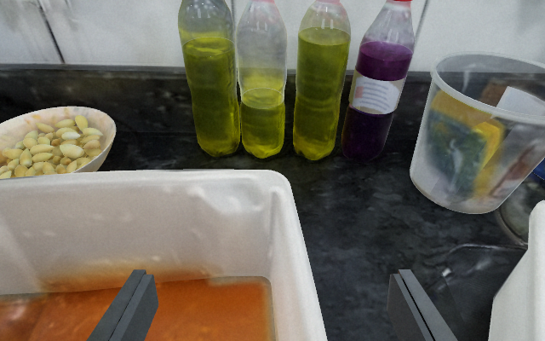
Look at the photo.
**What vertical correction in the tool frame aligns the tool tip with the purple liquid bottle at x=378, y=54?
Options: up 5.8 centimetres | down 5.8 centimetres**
up 5.8 centimetres

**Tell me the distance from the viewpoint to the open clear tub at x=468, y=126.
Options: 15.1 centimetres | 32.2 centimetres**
32.2 centimetres

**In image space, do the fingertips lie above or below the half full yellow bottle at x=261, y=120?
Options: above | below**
below

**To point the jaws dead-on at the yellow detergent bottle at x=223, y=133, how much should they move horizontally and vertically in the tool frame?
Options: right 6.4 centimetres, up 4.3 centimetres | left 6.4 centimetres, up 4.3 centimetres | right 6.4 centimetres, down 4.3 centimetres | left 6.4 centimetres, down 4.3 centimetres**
left 6.4 centimetres, down 4.3 centimetres

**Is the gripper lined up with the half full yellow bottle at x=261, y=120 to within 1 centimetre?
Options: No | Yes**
No

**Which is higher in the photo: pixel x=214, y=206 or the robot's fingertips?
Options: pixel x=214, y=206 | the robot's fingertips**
pixel x=214, y=206

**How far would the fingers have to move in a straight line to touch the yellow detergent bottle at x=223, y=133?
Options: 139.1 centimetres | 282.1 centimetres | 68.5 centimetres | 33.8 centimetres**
33.8 centimetres

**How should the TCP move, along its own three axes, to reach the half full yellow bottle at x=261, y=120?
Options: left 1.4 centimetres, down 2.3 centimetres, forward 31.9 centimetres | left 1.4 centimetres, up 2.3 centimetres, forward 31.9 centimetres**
left 1.4 centimetres, down 2.3 centimetres, forward 31.9 centimetres

